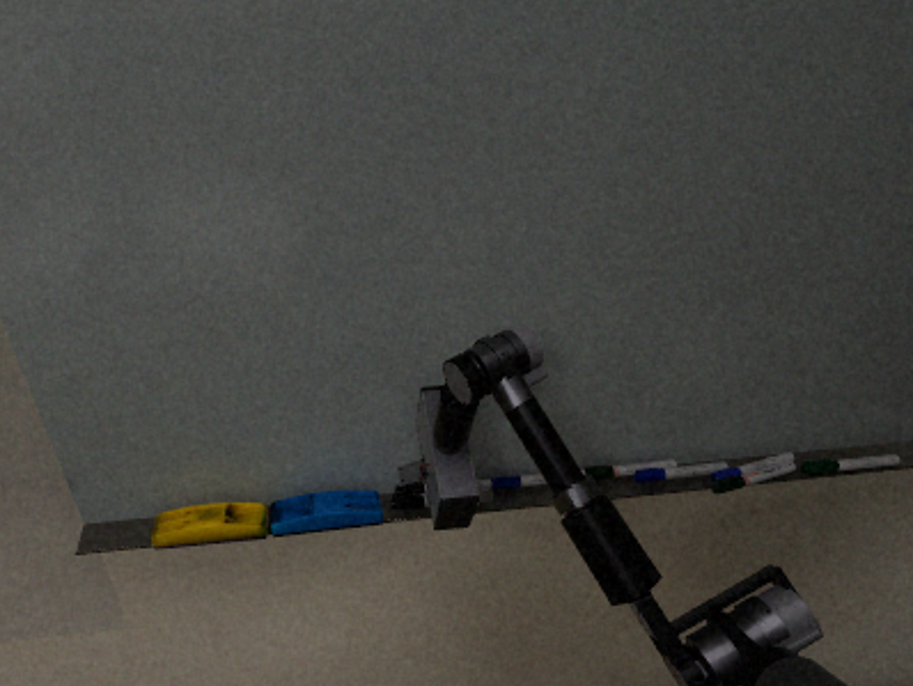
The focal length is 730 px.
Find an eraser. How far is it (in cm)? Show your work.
Pixel: (320, 508)
Endpoints: (270, 517), (380, 505)
Size in the image = sqrt((380 - 270)^2 + (517 - 505)^2) = 111 px
Real size: about 14.9 cm
Depth = focal length * real size / size in the image = 730 * 14.9 / 111 = 98.0 cm
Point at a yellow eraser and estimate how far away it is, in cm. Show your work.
Pixel: (173, 535)
Endpoints: (151, 530), (268, 518)
Size in the image = sqrt((268 - 151)^2 + (530 - 518)^2) = 118 px
Real size: about 15.2 cm
Depth = focal length * real size / size in the image = 730 * 15.2 / 118 = 94.0 cm
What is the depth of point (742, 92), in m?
0.749
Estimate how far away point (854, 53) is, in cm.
73.9
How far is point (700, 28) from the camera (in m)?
0.705
